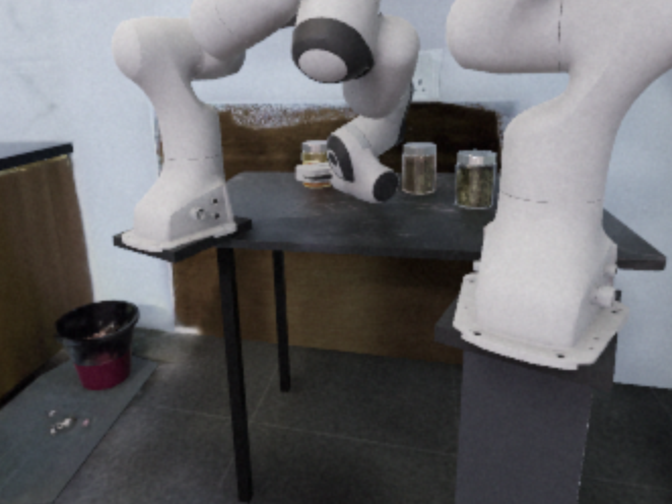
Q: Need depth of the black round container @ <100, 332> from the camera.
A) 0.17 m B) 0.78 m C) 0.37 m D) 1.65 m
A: D) 1.65 m
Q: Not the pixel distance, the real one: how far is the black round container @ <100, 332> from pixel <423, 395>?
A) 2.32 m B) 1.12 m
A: B) 1.12 m
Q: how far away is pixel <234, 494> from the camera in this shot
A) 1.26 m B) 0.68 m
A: A) 1.26 m
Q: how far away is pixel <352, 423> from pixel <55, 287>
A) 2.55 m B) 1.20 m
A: B) 1.20 m
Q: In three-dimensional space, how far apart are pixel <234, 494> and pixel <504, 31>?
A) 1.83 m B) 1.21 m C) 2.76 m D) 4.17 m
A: B) 1.21 m
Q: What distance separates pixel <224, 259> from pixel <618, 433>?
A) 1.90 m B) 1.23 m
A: B) 1.23 m
